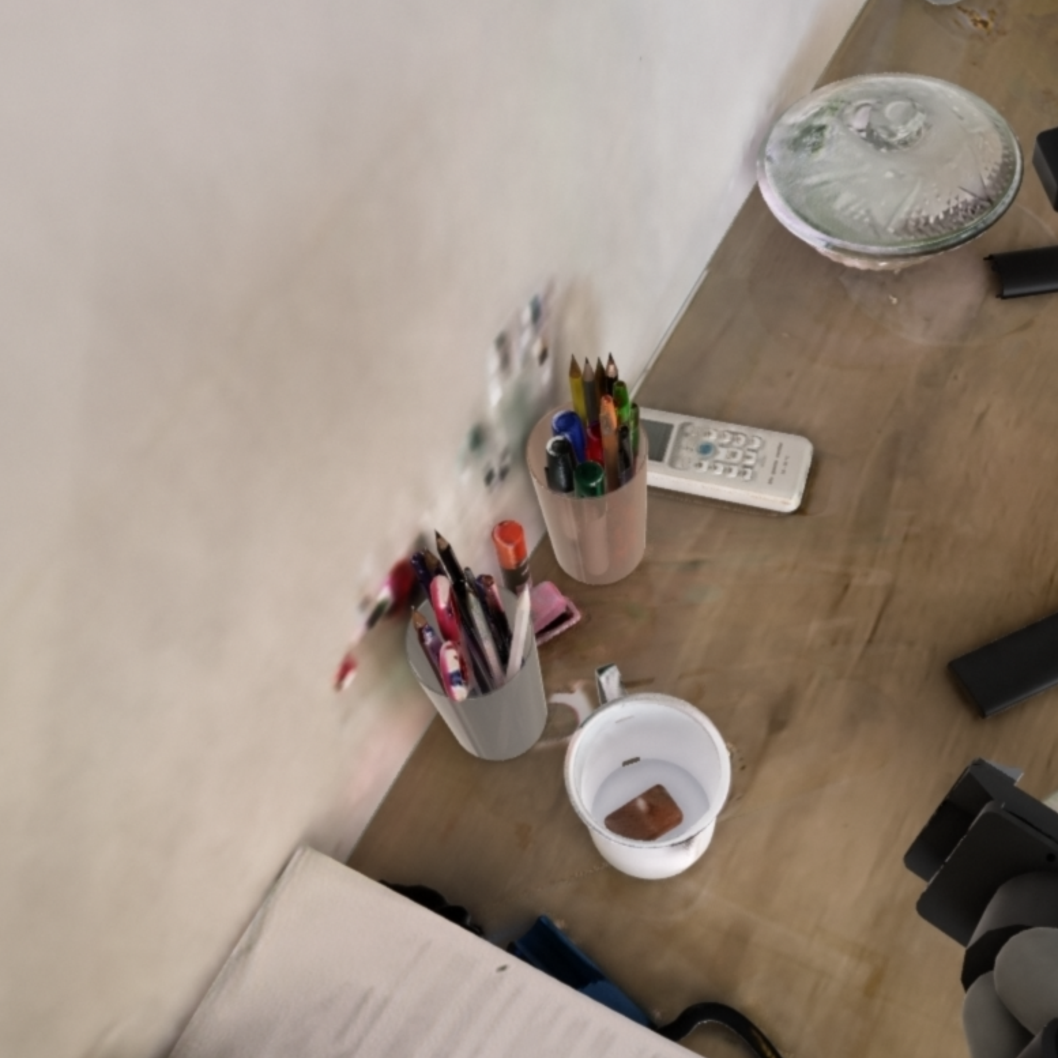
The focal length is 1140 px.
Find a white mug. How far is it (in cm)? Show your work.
Location: (671, 737)
Endpoints: (567, 750), (722, 804)
Size in the image = sqrt((722 - 567)**2 + (804 - 750)**2) = 164 px
True size ~ 8.6 cm
Distance from the camera = focal length * true size / size in the image = 1140 * 8.6 / 164 = 59.8 cm
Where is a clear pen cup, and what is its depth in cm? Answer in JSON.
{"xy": [609, 556], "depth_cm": 72.8}
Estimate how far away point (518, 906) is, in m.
0.678
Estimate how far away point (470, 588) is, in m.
0.610
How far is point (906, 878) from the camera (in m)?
0.654
